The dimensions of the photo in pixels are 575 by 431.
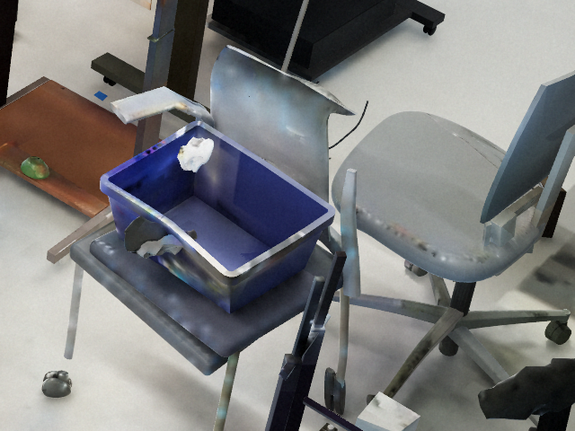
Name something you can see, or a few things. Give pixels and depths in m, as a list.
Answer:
- chair (139, 279): 4.034 m
- blue tote (189, 189): 4.281 m

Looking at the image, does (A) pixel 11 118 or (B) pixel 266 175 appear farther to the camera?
(A) pixel 11 118

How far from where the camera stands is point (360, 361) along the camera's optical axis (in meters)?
4.69

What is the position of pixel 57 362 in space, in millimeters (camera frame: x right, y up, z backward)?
(-578, -368, -4510)

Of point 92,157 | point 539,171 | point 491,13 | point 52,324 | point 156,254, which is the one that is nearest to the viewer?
point 156,254

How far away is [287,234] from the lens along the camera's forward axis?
13.593 feet

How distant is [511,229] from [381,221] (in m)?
0.31

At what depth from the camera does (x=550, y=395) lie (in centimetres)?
372.2

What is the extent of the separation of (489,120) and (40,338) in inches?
70.05

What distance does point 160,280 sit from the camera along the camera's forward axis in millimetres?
4031

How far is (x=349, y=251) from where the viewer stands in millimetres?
4134

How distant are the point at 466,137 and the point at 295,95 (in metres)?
0.61

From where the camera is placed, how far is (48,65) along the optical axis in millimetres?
5521

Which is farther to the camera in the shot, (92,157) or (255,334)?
(92,157)

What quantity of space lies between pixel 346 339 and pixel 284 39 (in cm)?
146.2

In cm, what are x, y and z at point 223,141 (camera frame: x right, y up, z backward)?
(-14.8, 17.1, -415.4)

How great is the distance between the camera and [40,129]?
16.793 ft

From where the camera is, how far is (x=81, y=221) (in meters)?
4.96
